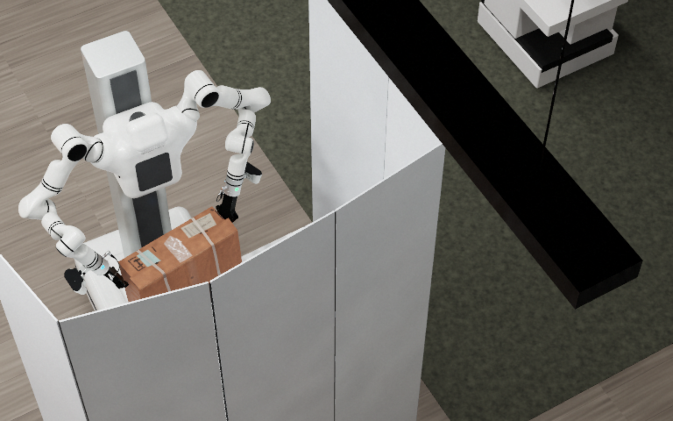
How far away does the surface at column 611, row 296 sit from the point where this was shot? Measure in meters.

Approximately 5.6 m.

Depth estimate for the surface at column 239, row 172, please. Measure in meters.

Approximately 4.5 m.

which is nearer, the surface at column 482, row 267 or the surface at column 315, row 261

The surface at column 315, row 261.

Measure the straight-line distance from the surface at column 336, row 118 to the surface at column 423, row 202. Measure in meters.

Approximately 0.7 m.

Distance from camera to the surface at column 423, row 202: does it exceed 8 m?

No.

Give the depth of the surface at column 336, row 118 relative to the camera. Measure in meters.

Approximately 4.6 m.

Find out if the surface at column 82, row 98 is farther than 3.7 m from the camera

Yes.

